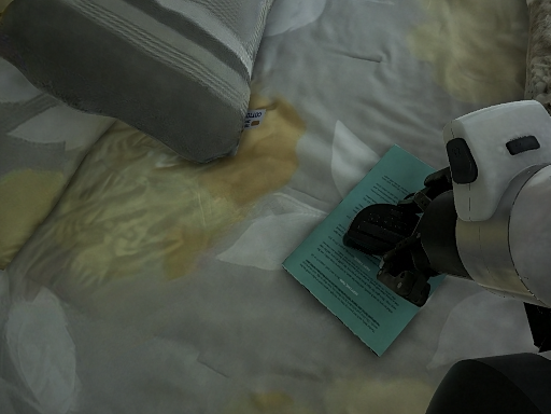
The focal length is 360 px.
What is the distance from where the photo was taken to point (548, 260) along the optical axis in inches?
7.26

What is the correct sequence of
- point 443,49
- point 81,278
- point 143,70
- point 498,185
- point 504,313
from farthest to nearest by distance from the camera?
point 443,49 → point 81,278 → point 143,70 → point 504,313 → point 498,185

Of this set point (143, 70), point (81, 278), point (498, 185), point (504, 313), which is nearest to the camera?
point (498, 185)

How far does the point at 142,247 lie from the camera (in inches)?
20.95

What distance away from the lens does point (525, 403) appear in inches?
4.92

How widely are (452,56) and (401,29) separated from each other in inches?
4.35

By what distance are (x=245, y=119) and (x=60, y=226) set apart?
1.120 feet

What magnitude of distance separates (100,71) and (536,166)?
0.468 meters

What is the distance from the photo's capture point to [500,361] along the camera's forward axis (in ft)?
0.492

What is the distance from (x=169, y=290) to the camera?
0.506 meters

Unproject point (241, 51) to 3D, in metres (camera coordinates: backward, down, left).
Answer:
(-0.573, -0.245, 0.053)

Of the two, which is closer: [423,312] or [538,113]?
[538,113]

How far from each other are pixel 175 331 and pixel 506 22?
70.8cm

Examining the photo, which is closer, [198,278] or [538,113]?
[538,113]

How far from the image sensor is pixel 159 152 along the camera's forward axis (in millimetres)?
586

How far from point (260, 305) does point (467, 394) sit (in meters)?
0.354

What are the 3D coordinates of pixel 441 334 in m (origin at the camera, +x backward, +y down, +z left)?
(-0.435, 0.152, -0.198)

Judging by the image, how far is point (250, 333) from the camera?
0.466 meters

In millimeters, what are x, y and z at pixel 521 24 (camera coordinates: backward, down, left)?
(-597, -299, -403)

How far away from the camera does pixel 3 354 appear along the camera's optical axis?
0.521 m

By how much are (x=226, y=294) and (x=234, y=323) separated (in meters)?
0.040

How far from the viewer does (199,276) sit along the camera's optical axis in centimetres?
51.0

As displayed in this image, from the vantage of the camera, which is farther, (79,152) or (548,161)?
(79,152)
